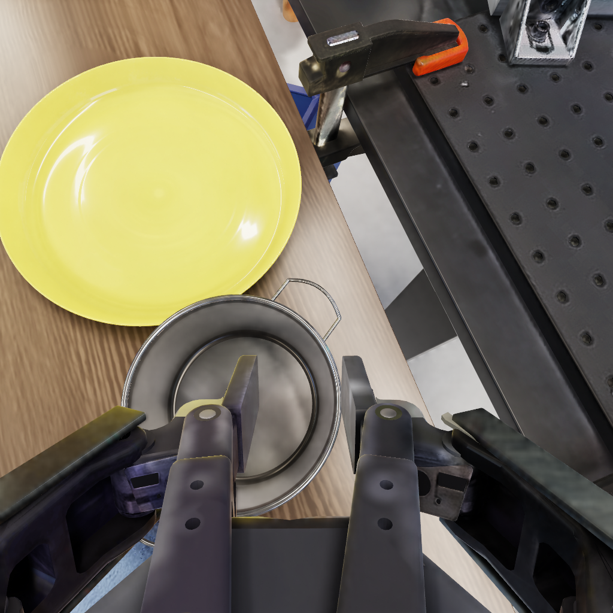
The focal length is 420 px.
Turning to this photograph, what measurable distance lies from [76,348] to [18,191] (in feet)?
0.35

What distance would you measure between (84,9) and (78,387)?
0.911ft

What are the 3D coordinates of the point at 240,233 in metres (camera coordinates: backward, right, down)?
(-0.274, -0.042, -0.047)

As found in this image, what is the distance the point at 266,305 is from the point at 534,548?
0.14 meters

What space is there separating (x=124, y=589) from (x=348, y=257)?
23.3 cm

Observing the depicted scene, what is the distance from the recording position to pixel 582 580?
71 mm

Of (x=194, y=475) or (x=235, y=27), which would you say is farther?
(x=235, y=27)

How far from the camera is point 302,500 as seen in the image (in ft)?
0.79

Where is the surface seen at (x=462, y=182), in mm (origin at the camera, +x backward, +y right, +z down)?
(-257, 94, -75)

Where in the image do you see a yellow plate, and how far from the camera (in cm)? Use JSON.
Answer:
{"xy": [145, 139], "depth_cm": 28.5}

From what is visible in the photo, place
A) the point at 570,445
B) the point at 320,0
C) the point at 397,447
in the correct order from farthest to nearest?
the point at 320,0 > the point at 570,445 > the point at 397,447

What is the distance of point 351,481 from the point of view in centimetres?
24.5

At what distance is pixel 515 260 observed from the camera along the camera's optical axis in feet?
0.78

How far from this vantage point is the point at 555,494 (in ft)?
0.26

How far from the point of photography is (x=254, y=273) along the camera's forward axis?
26.5 centimetres

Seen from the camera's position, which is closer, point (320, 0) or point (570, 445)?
point (570, 445)

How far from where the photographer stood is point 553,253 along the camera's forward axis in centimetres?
24.0

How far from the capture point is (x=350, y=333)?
267 mm
